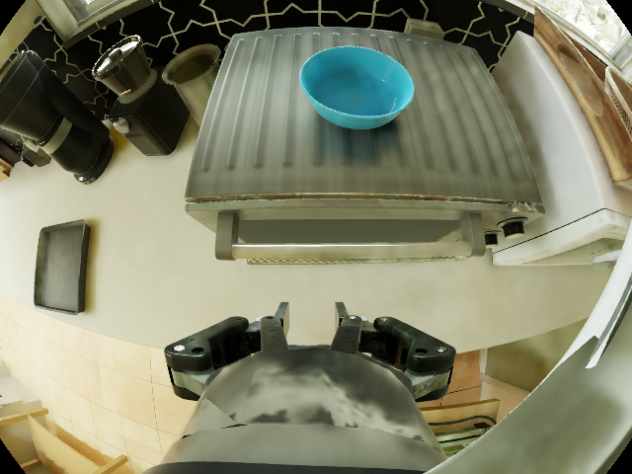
<question>Which one is farther, camera-wise: the spot at pixel (494, 271) or the blue bowl seen at (341, 94)?</question>
<answer>the spot at pixel (494, 271)</answer>
<question>What's the camera depth reading for the coffee grinder seen at (149, 101)?</question>
<answer>40.2 centimeters</answer>
<question>Give me the direct distance from the tall black coffee appliance seen at (78, 153) to the spot at pixel (138, 224).</question>
<answer>28.1 centimeters</answer>
<question>The tall black coffee appliance seen at (78, 153) is how far from the camera?</question>
<answer>44.0 centimeters</answer>
